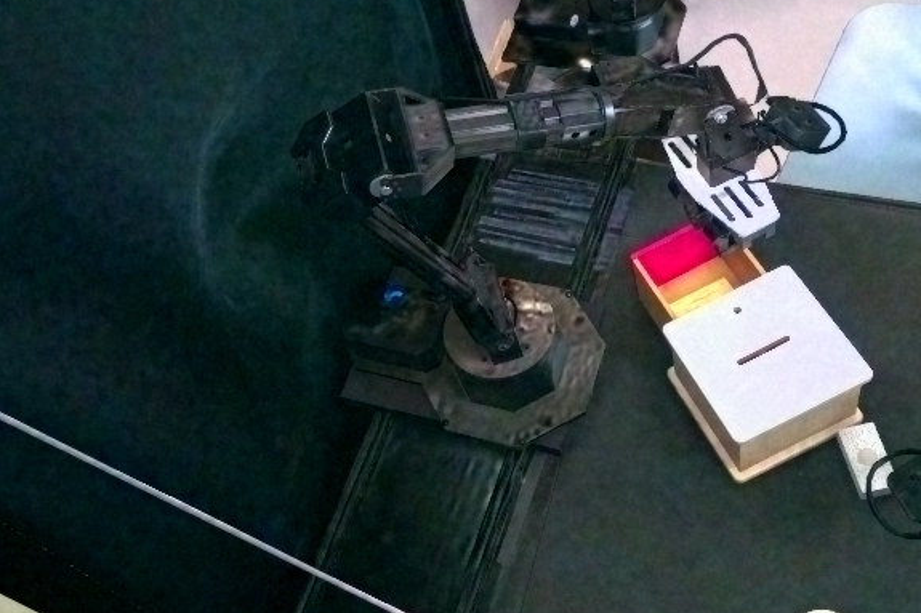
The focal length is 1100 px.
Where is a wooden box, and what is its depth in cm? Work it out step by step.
Location: (785, 348)
Opposite edges: (677, 230), (816, 446)
Span in pixels = √((816 - 677)² + (446 - 230)²) = 257 px
Real span ≈ 27.0 cm
Distance = focal length · real span / span in pixels = 1100 · 27.0 / 257 = 115.6 cm
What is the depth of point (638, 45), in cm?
144.6
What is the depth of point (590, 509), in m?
1.178
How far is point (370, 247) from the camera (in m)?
1.355
